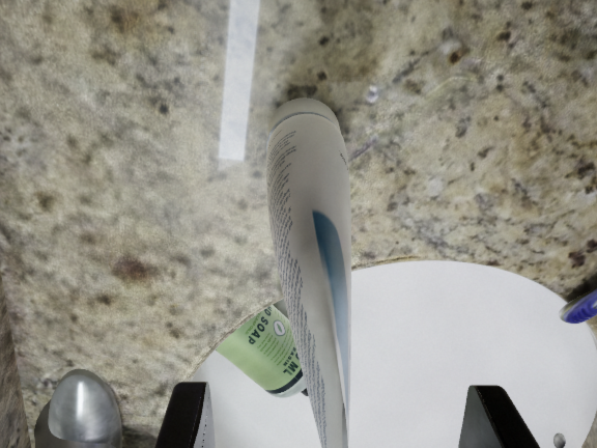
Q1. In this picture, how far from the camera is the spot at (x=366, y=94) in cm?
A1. It's about 24.2 cm away.

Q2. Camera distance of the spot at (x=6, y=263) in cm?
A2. 29.2 cm from the camera.

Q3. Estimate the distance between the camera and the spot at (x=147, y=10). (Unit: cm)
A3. Close to 22.0 cm.

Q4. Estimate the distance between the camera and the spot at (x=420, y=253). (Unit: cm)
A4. It's about 29.3 cm away.

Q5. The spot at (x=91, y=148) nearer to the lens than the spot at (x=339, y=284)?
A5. No.

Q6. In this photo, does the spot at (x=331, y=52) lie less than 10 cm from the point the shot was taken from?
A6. No.

